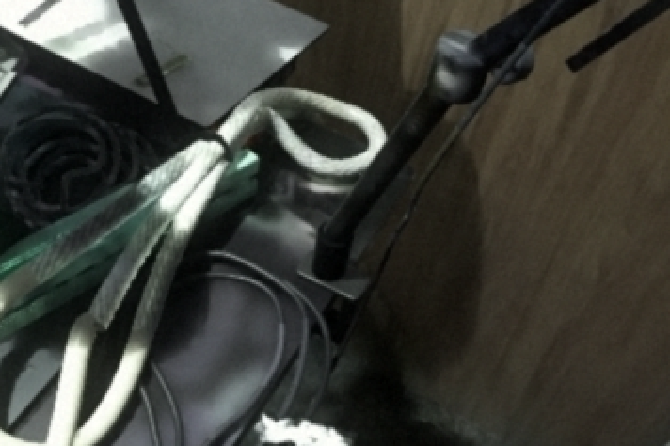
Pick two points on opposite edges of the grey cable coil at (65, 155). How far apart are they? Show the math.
Actual span ≈ 11.2 cm
Edge pixels: (3, 187), (123, 126)
Apparent span = √((123 − 3)² + (187 − 126)²) = 135 px
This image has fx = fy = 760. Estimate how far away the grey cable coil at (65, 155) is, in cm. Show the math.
Depth = focal length × actual span ÷ apparent span = 760 × 11.2 ÷ 135 = 63.1 cm
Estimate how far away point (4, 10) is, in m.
0.67
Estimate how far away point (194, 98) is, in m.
0.63
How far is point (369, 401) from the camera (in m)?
1.52
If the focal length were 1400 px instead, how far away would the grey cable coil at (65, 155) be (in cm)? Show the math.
Depth = focal length × actual span ÷ apparent span = 1400 × 11.2 ÷ 135 = 116.1 cm
